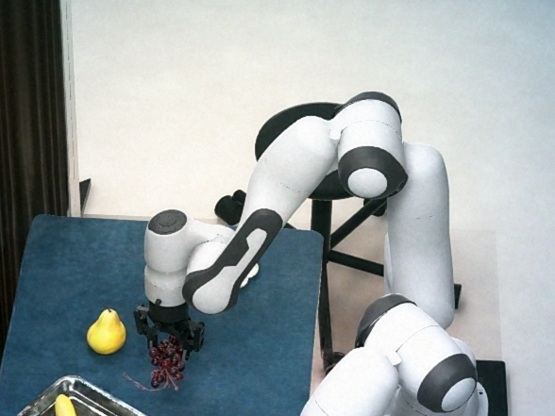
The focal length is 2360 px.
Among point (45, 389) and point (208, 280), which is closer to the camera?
point (208, 280)

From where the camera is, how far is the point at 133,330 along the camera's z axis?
4670 mm

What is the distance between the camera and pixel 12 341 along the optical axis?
15.195 ft

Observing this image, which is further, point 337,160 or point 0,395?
point 0,395

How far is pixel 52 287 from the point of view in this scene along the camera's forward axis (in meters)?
4.76

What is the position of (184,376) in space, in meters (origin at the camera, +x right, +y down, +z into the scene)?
(-0.180, 0.327, 4.577)

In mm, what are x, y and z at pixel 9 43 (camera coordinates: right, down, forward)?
(-526, -323, 4640)

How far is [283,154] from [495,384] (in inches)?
64.32

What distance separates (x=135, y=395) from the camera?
178.57 inches

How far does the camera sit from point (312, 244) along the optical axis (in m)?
4.87

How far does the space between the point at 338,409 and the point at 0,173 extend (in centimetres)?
141.5

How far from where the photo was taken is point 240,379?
4.58 meters

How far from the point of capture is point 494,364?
5.61m

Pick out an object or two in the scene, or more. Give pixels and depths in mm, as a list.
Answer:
- yellow banana (65, 407): 4459 mm
- yellow pear (103, 336): 4579 mm

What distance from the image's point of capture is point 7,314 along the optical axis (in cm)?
505.6

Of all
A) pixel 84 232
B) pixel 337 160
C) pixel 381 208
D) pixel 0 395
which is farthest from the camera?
pixel 381 208

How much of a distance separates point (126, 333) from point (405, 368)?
3.724ft

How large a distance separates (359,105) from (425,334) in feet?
1.97
